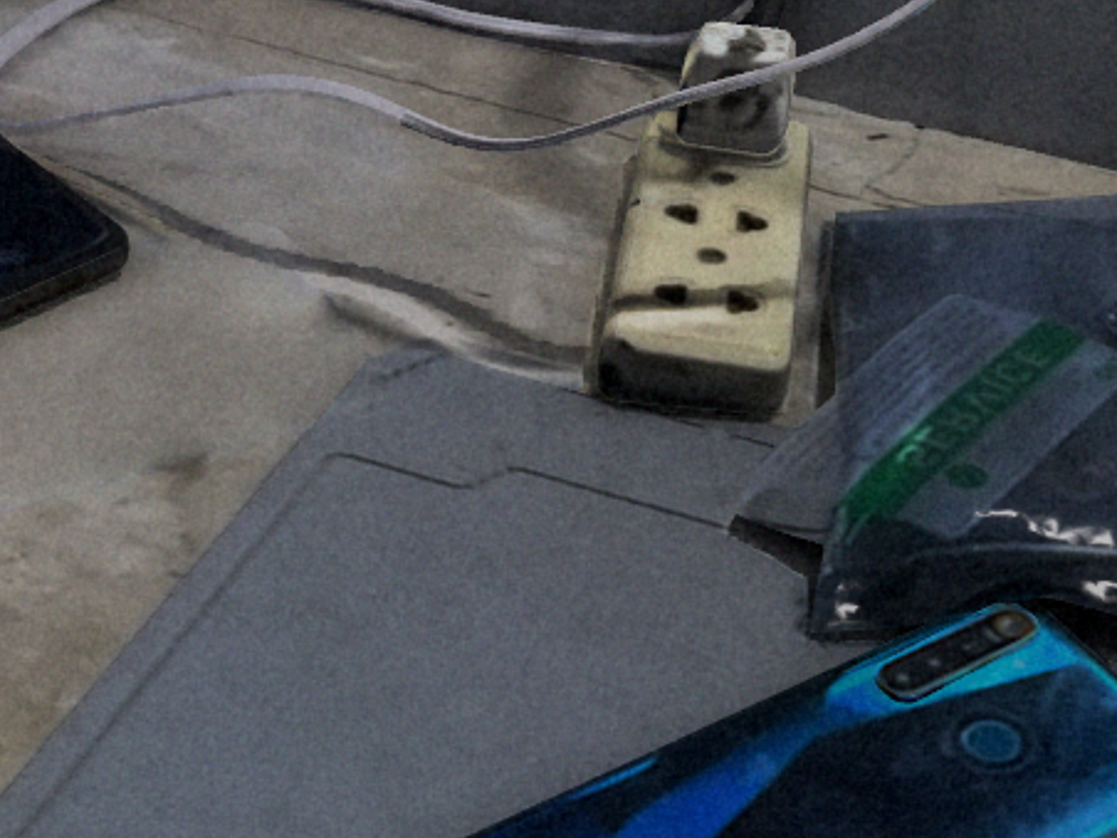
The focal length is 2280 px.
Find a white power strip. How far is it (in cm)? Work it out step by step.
Location: (735, 243)
Opposite edges: (618, 253), (800, 270)
Apparent size = sqrt((800 - 618)**2 + (270 - 253)**2) = 183 px
Physical size ~ 4.8 cm
Distance from the camera = focal length * physical size / apparent size = 2280 * 4.8 / 183 = 59.8 cm
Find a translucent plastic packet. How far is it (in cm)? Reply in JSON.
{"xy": [1004, 334], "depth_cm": 55.9}
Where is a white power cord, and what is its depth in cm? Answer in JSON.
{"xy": [55, 11], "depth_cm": 70.2}
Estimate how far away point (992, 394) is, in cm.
53.6
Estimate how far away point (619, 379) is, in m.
0.566
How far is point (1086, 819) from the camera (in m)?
0.458
